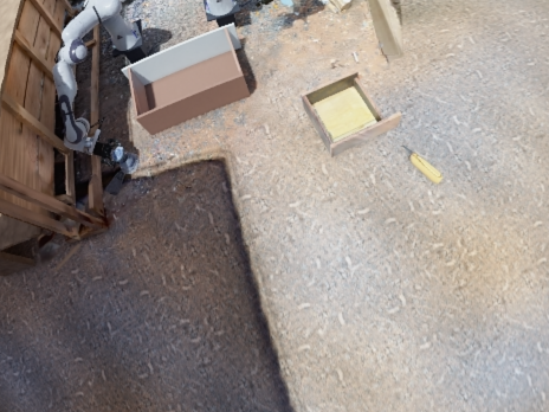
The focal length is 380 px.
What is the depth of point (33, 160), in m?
1.58
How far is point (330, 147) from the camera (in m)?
1.80
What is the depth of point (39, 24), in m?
1.76
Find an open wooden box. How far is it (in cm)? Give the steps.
Pixel: (343, 98)
Opposite edges: (337, 78), (366, 140)
Size in pixels = sqrt((366 - 337)^2 + (140 - 78)^2) = 68 px
Real size: about 35.7 cm
Depth = focal length * real size / size in pixels = 380 * 35.7 / 68 = 199.5 cm
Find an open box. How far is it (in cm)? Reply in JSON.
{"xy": [182, 79], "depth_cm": 207.2}
